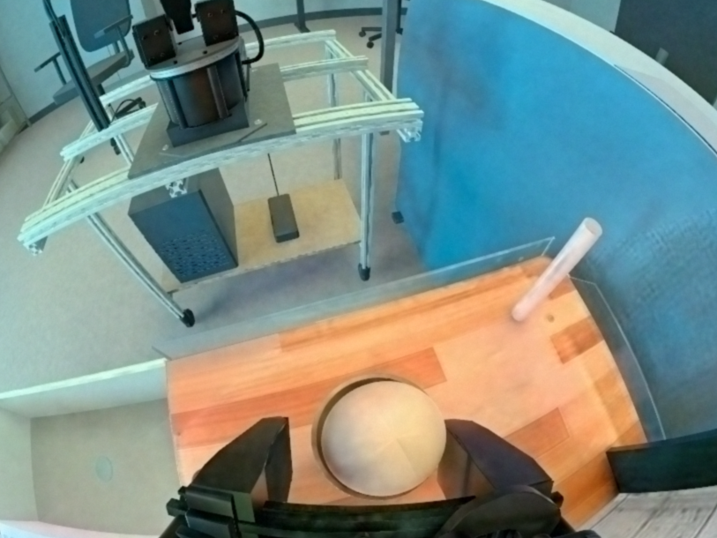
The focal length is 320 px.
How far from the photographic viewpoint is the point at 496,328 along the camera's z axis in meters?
0.254

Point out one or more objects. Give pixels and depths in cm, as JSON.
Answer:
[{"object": "white cylindrical rod", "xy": [578, 250], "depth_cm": 17.2}, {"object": "wooden egg", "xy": [400, 419], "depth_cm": 8.1}]

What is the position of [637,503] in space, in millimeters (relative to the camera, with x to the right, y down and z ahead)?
(215, 175, 128)

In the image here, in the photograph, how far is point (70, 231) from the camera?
41.55 inches

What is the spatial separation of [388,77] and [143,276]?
1.080 meters

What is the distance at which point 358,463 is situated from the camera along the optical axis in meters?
0.076

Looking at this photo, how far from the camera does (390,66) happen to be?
3.440 feet

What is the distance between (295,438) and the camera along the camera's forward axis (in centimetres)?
20.6

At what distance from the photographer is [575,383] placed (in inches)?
8.76

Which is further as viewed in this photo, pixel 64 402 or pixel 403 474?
pixel 64 402

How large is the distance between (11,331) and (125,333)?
0.769 meters

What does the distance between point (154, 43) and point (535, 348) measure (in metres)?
0.439

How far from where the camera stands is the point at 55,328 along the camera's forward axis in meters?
0.792

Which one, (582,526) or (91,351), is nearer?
(582,526)

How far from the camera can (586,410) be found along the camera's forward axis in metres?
0.208

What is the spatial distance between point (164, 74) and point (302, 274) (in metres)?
0.734

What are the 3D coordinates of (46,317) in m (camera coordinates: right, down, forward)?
(-1.219, 0.178, 0.813)

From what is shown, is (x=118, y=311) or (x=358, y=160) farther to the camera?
(x=358, y=160)
